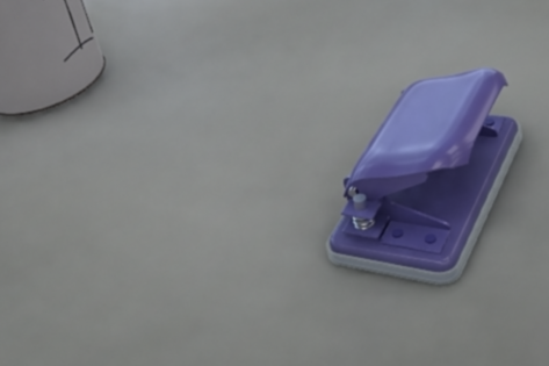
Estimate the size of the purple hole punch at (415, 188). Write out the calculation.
Physical size ≈ 9.0 cm
Edge pixels: (382, 261), (469, 71)
Size in the image = √((469 − 382)² + (261 − 71)²) = 209 px
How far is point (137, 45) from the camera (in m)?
0.561
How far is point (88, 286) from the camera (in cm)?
37.4
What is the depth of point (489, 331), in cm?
30.7
